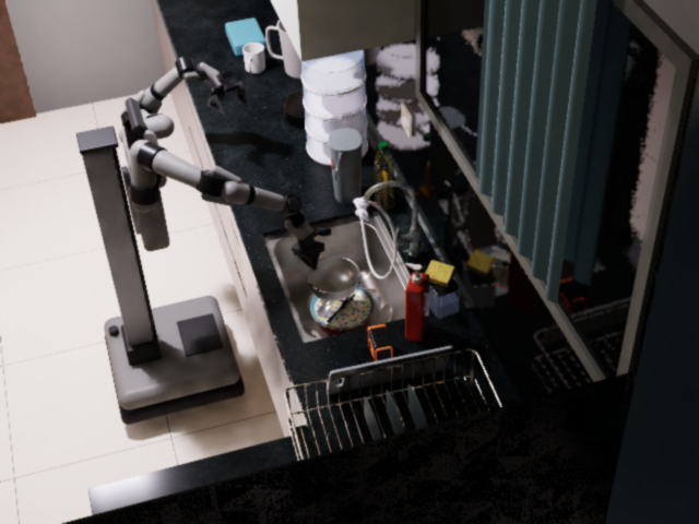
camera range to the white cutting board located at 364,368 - 10 ft
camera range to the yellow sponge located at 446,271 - 11 ft
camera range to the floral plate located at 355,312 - 13 ft
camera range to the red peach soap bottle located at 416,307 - 11 ft
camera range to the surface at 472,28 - 10 ft
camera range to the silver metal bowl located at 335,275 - 13 ft
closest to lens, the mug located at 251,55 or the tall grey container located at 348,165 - the tall grey container
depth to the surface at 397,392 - 11 ft
